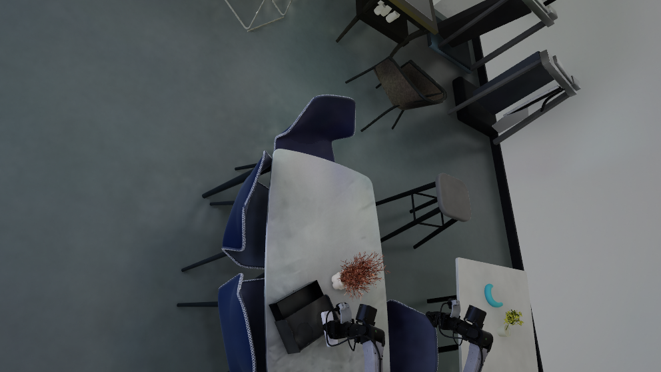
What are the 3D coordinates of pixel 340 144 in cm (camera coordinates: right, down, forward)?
(8.0, -32.3, 349.2)

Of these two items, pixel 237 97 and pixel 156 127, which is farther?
pixel 237 97

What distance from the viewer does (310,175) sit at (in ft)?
7.239

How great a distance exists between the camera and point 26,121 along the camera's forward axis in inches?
84.18

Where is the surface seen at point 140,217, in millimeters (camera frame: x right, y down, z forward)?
(-981, 160, 2329)

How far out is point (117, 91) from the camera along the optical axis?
247.8 cm

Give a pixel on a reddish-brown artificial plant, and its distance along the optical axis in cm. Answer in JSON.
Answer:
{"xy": [359, 273], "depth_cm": 201.5}

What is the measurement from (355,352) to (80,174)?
157.0 cm

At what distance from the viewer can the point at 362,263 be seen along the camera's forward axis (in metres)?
2.026

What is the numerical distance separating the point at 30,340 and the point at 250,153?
1.524m

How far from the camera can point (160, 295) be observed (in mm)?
2264

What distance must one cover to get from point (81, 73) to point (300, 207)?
1.394m

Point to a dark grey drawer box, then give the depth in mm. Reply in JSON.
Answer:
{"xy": [301, 313], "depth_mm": 1818}

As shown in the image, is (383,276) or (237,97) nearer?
(383,276)

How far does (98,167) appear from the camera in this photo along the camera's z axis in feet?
7.472

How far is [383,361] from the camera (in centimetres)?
209.6

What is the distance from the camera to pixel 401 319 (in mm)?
2364

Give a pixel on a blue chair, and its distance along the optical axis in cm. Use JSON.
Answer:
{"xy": [242, 243], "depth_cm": 191.5}

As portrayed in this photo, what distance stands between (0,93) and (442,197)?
2.508 meters

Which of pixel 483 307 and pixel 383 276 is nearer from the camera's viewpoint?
pixel 383 276
